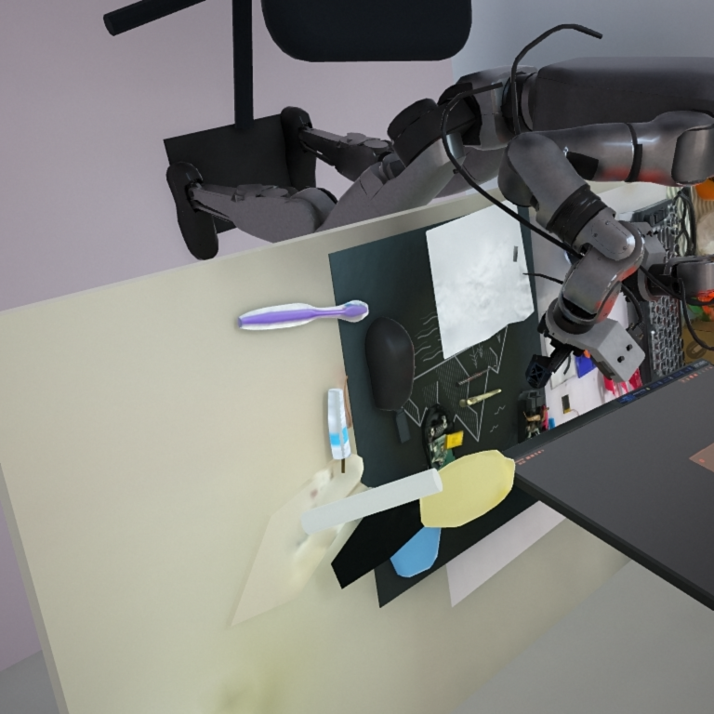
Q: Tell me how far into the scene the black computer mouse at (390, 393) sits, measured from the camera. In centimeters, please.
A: 108.0
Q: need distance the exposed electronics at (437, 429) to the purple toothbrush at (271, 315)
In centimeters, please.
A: 33.8
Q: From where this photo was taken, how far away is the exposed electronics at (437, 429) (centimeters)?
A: 117.8
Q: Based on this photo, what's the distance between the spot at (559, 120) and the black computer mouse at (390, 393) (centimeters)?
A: 43.6
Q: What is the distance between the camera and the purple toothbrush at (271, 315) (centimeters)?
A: 95.9
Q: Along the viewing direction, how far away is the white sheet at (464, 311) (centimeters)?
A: 120.4
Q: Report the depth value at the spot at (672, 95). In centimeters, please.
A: 101.3
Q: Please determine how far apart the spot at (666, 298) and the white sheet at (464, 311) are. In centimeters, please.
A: 51.1
